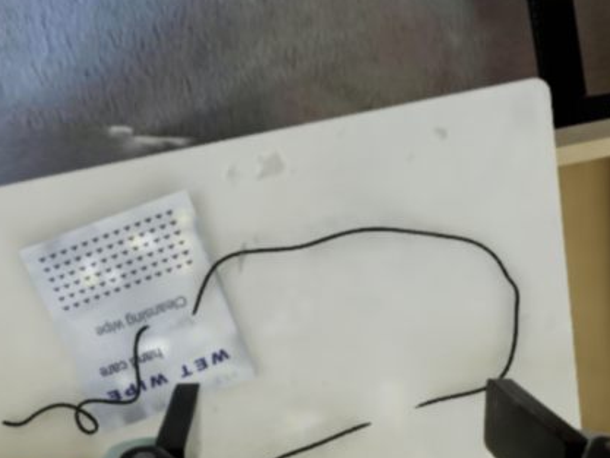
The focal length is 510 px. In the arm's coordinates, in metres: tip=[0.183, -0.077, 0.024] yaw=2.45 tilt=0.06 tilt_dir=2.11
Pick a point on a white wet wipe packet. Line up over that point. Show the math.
White wet wipe packet: at (94, 290)
Where the gripper would land: (311, 341)
Error right in the image ≈ -0.084 m
Error up in the image ≈ 0.024 m
Image right, in the arm's axes = (cos(yaw), sin(yaw)) = (cos(2.45), sin(2.45)) = (-0.770, 0.638)
Image up, in the arm's axes = (-sin(yaw), cos(yaw)) = (-0.638, -0.770)
Move = error right × image right + error up × image up = -0.084 × (-0.770, 0.638) + 0.024 × (-0.638, -0.770) = (0.049, -0.072) m
New position = tip + move = (0.183, -0.077) + (0.049, -0.072) = (0.232, -0.149) m
Length of the move = √(0.049² + (-0.072)²) = 0.087 m
Already lined up (within 0.02 m)? 0.087 ≥ 0.02, so no
